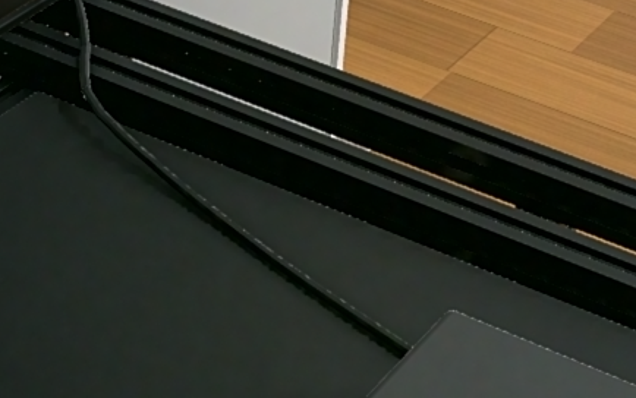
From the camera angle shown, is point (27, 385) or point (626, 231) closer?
point (27, 385)

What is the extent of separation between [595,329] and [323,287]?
0.506 ft

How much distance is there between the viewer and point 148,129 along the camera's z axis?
1.251 metres

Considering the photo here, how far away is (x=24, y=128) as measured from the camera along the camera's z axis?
124.2 centimetres

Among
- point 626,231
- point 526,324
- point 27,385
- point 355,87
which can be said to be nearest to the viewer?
point 27,385

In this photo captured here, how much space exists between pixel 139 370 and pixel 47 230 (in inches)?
5.39

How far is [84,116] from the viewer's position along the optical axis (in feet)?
4.126

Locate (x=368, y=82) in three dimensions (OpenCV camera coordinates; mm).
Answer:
(32, -74, 1269)

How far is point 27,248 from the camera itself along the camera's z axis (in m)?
1.139

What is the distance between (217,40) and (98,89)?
0.096 meters

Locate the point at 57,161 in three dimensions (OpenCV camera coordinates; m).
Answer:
(-0.158, -0.023, 1.214)

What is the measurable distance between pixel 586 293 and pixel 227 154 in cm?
24.2

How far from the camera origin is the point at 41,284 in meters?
1.112

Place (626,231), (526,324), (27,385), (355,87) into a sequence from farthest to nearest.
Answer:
(355,87)
(626,231)
(526,324)
(27,385)

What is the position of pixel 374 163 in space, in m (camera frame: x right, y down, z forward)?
(0.034, -0.021, 1.192)

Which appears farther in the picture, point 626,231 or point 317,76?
point 317,76

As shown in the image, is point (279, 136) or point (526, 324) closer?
point (526, 324)

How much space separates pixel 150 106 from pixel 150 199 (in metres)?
0.079

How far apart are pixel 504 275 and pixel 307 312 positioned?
0.408ft

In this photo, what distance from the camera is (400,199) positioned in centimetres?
116.8

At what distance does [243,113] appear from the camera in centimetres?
122.9

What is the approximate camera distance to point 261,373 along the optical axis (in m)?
1.061

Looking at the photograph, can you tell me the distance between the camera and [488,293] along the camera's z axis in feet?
3.717
